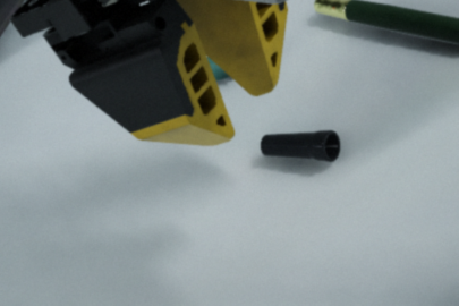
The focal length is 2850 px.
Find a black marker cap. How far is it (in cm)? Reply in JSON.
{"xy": [294, 143], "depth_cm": 125.3}
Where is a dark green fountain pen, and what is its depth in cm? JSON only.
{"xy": [382, 11], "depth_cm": 131.2}
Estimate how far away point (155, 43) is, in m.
1.183
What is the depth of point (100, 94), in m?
1.216
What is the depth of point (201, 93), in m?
1.204
